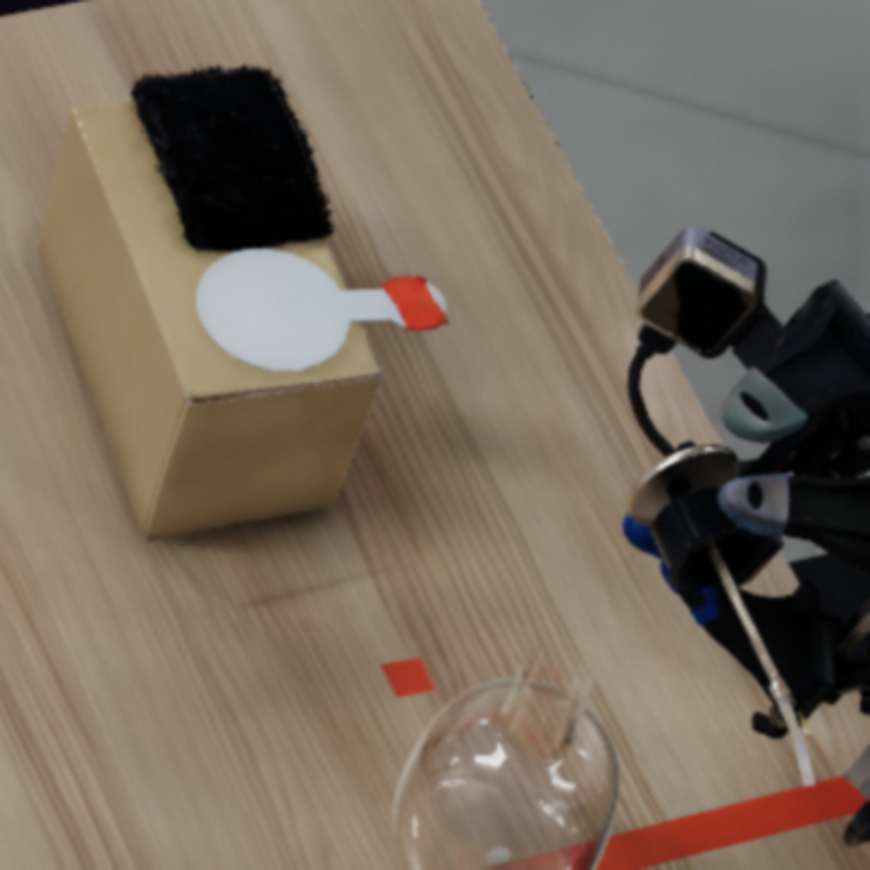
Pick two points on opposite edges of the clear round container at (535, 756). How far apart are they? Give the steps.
True size ~ 9.1 cm
Edge pixels: (409, 756), (616, 756)
Apparent size = 616 - 409 = 207 px
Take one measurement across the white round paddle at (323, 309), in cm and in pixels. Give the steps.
True size ~ 11.8 cm
Edge pixels: (195, 309), (446, 309)
Apparent size = 446 - 195 = 251 px
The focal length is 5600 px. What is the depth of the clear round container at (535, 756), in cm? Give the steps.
Distance = focal length * true size / apparent size = 5600 * 9.1 / 207 = 246.2 cm
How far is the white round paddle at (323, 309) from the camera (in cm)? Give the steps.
Distance = focal length * true size / apparent size = 5600 * 11.8 / 251 = 263.3 cm
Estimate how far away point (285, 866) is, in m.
2.49
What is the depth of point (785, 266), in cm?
373.9
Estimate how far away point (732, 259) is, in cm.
238.8
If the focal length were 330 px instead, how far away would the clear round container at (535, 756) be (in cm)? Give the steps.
Distance = focal length * true size / apparent size = 330 * 9.1 / 207 = 14.5 cm
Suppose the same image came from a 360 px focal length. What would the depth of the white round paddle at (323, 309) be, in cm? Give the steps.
Distance = focal length * true size / apparent size = 360 * 11.8 / 251 = 16.9 cm
